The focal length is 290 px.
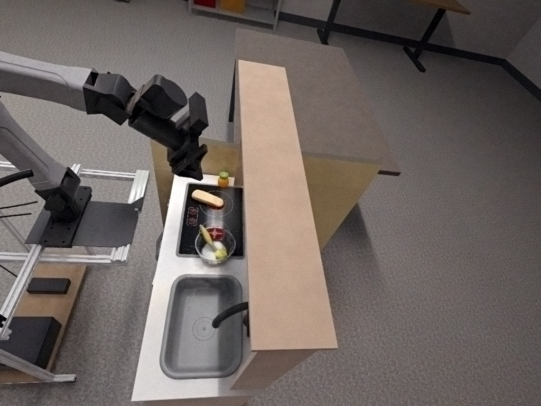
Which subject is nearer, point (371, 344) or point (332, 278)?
point (371, 344)

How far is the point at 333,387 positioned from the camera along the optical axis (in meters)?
1.305

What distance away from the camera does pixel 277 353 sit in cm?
38.1

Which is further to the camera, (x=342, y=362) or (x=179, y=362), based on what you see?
(x=342, y=362)

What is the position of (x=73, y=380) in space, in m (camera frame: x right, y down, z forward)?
(-0.733, 0.660, 1.086)

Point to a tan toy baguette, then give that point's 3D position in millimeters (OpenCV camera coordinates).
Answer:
(205,196), at (-205, -21, 928)

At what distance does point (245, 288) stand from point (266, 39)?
1.610 meters

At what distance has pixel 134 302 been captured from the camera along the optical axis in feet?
4.455

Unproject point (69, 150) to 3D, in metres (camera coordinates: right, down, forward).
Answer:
(-1.258, -0.329, 1.829)

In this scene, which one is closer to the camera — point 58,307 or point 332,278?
point 58,307

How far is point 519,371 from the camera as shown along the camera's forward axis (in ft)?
5.019

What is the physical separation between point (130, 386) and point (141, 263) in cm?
53.8

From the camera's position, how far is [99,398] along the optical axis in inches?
44.05

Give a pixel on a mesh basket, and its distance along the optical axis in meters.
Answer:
[207, 256], 0.827 meters

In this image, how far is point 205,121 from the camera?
1.901ft

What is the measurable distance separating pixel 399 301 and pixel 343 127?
1018 mm

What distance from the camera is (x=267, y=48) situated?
1.741 metres

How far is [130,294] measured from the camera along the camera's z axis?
1.375 meters

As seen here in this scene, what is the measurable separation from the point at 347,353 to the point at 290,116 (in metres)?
1.262
